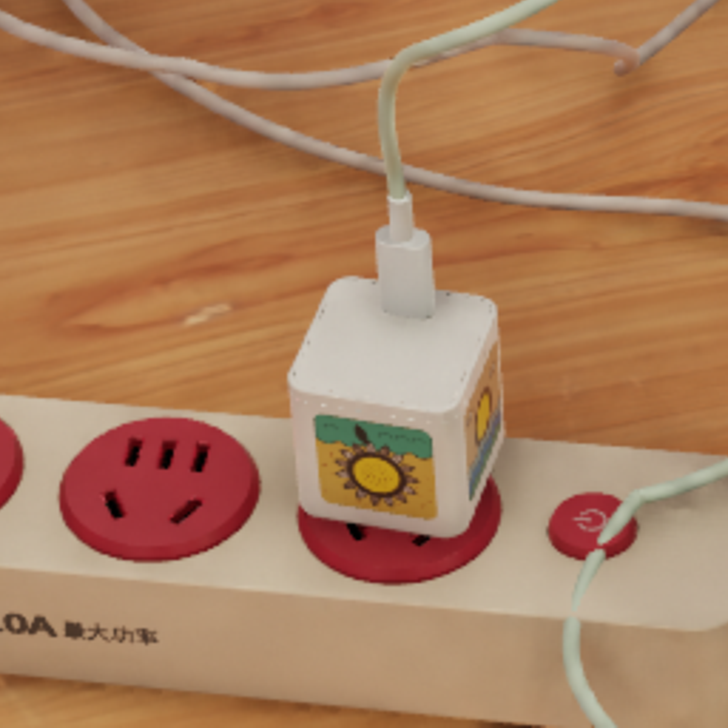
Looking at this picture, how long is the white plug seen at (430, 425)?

2.5 inches.

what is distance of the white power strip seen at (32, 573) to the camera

34.8 inches.

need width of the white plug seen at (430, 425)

1.5 inches.

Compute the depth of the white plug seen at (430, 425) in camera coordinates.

33.8 inches.

